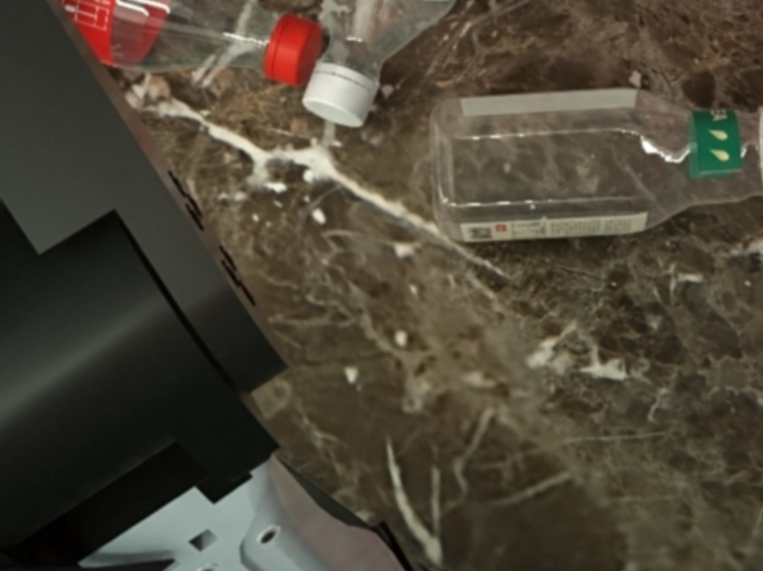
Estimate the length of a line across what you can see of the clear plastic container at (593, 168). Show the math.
Actual size: about 6.6 cm
Edges: (598, 88), (606, 235)
Size in the image = sqrt((606 - 598)^2 + (235 - 88)^2) = 147 px
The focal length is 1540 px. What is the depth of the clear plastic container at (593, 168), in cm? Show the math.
Depth = focal length * actual size / size in the image = 1540 * 6.6 / 147 = 69.1 cm
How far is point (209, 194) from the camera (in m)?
0.70
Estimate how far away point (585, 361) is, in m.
0.68
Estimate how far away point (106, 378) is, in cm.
29.2
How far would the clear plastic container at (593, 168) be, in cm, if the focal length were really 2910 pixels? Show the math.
Depth = focal length * actual size / size in the image = 2910 * 6.6 / 147 = 130.7 cm
